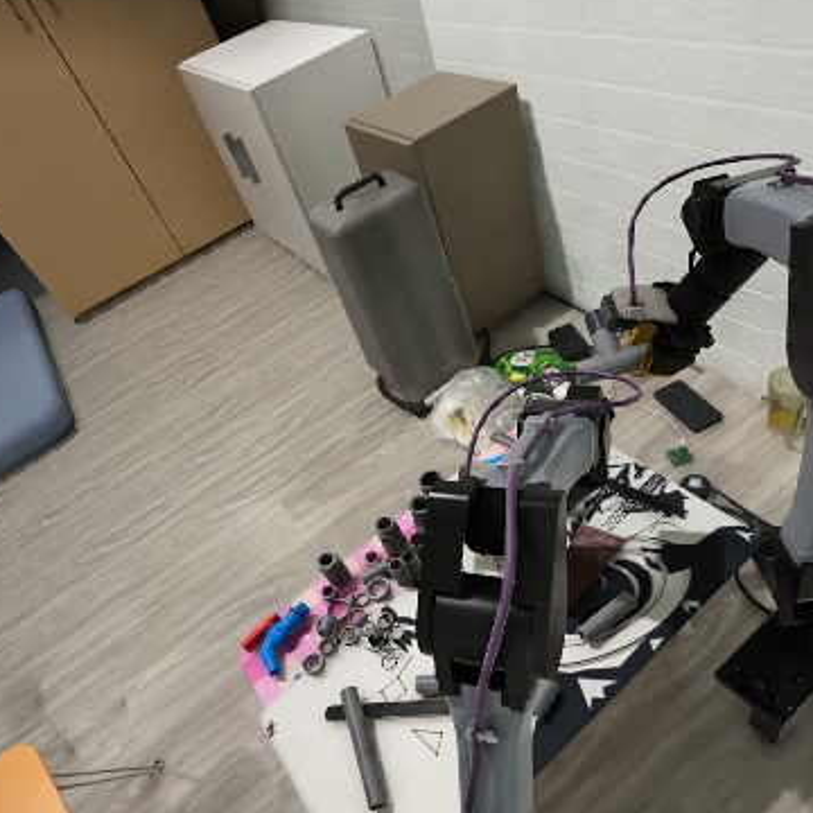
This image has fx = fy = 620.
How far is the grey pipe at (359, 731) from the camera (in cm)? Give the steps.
True span: about 14.2 cm
Edges: (348, 686), (379, 808)
Apparent span = sqrt((379 - 348)^2 + (808 - 686)^2) = 126 px
Depth = focal length * true span / apparent span = 620 * 14.2 / 126 = 69.9 cm
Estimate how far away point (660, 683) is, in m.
0.987
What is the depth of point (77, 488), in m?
1.743
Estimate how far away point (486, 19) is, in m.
1.318
